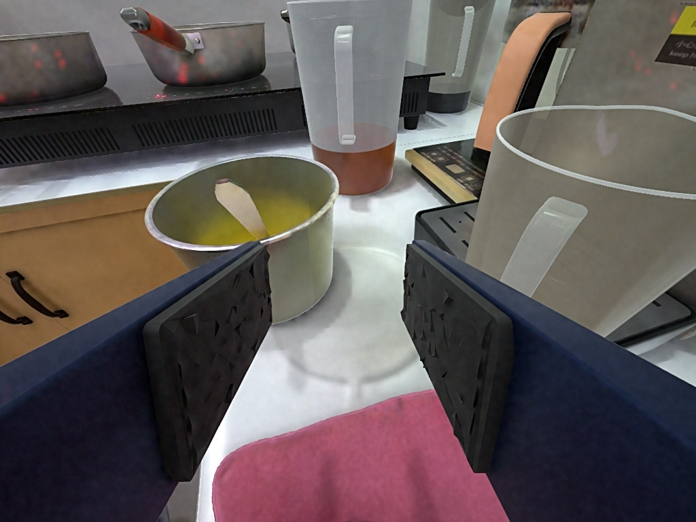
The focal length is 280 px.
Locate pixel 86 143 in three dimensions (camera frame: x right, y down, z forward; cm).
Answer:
(-42.3, -19.1, 44.9)

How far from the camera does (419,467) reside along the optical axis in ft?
0.524

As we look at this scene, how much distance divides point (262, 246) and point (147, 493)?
5.6 cm

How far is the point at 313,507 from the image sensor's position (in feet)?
0.488

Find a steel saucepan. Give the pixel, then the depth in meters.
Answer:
(76, 68), 0.457 meters

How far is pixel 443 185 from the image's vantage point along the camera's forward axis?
1.149ft

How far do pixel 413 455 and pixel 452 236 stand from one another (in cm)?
17.4

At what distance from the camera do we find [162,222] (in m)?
0.206

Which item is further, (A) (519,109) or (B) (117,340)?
(A) (519,109)

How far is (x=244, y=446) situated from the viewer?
17.1cm

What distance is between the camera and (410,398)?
18.8 cm

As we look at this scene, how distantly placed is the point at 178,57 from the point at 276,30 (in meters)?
0.548

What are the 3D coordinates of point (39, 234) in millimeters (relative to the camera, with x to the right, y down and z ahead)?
(-516, -44, 465)

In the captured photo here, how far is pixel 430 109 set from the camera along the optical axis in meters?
0.665

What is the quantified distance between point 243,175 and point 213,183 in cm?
2.9

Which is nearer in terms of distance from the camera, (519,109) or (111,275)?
(519,109)

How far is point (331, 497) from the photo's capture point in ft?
0.496

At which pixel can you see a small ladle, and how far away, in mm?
[228, 189], 112 mm

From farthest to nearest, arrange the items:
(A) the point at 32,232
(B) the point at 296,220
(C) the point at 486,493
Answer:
(A) the point at 32,232
(B) the point at 296,220
(C) the point at 486,493
